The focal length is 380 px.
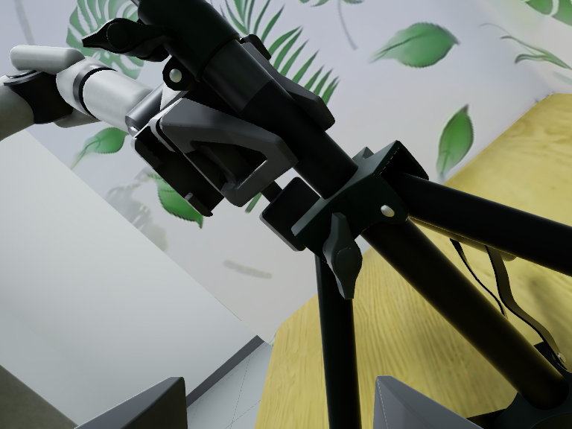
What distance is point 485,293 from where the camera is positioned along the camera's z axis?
0.367m

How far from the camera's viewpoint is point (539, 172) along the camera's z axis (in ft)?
1.466

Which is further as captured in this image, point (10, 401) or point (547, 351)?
point (10, 401)

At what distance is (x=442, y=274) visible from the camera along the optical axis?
0.178 metres

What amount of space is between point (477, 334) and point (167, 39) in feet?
0.635

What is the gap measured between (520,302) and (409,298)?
147 mm

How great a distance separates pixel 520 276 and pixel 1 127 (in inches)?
24.68

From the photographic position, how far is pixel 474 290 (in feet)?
0.602

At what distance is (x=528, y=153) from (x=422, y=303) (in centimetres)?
25.1

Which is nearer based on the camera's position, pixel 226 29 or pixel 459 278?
pixel 226 29

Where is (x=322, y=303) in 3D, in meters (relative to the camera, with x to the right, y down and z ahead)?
(0.017, 0.043, 0.182)

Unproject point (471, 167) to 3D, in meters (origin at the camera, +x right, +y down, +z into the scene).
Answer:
(0.291, -0.073, 0.599)

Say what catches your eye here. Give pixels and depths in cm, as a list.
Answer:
- black tripod stand (196, 45): 15.6 cm

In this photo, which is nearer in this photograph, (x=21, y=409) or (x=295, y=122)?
(x=295, y=122)

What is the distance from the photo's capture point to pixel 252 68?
16.2 centimetres

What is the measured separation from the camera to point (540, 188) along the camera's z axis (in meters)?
0.424

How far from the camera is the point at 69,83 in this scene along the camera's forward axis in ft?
1.506

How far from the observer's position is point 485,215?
139 mm
